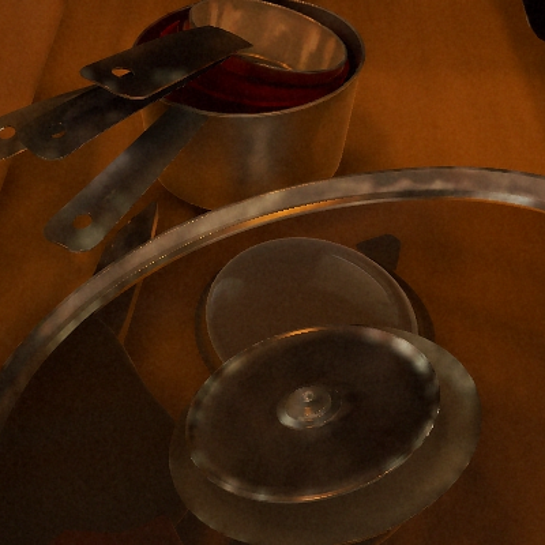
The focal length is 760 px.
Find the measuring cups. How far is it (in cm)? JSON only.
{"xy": [275, 60], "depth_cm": 31.5}
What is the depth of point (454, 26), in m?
0.379
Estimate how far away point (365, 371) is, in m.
0.183
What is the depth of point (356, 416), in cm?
17.1
